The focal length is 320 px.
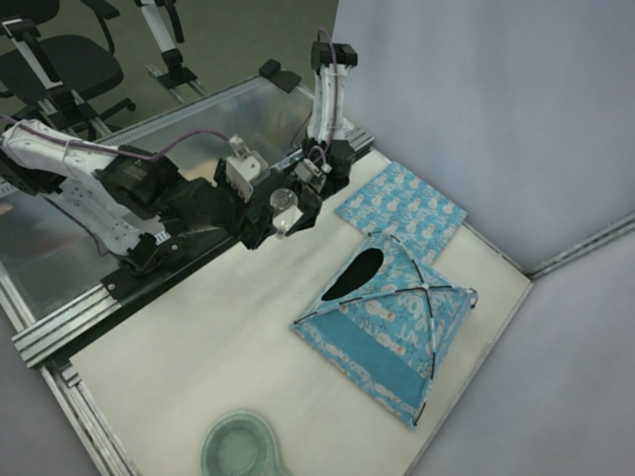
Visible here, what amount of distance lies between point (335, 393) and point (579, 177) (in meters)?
0.839

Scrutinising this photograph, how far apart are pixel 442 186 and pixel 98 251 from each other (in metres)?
1.070

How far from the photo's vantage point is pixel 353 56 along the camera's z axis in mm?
735

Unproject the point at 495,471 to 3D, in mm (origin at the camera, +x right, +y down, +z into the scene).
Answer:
(296, 390, 530)

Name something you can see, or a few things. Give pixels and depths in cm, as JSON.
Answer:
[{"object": "blue patterned mat", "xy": [407, 196], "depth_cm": 112.6}, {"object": "blue pet tent", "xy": [400, 317], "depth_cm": 66.3}]

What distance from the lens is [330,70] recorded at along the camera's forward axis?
73.8 centimetres

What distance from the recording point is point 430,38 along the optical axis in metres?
0.902

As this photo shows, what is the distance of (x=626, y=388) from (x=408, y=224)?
26.84 inches

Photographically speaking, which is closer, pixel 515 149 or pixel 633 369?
pixel 633 369

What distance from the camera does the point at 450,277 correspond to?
996 mm

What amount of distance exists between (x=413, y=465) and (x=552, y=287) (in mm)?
631

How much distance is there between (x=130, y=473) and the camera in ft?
2.200

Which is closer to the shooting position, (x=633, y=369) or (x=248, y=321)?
(x=633, y=369)

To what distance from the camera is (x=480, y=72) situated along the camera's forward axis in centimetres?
85.8

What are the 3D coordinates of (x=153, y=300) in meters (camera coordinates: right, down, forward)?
(-0.434, 0.165, 0.841)

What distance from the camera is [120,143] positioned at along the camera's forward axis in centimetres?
105.0

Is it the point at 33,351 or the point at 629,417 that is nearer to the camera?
the point at 629,417

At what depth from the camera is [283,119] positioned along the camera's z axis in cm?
122.5
